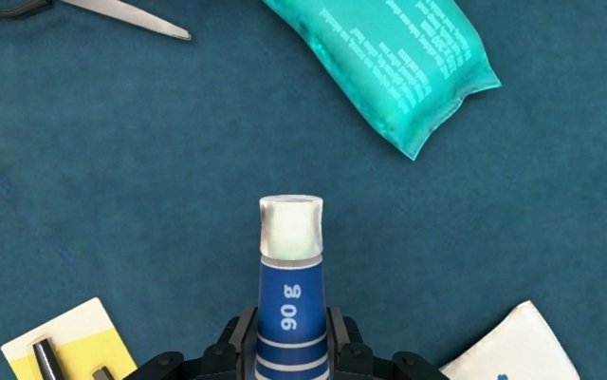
1. the point at [295, 278] or the scissors at [126, 10] nearer to camera
point at [295, 278]
2. How far into the scene is the point at [140, 118], counting from the camera? Measure in m. Number only.
0.24
3. What is the distance between the camera and the point at [602, 191]? Measure in m. Number only.
0.24
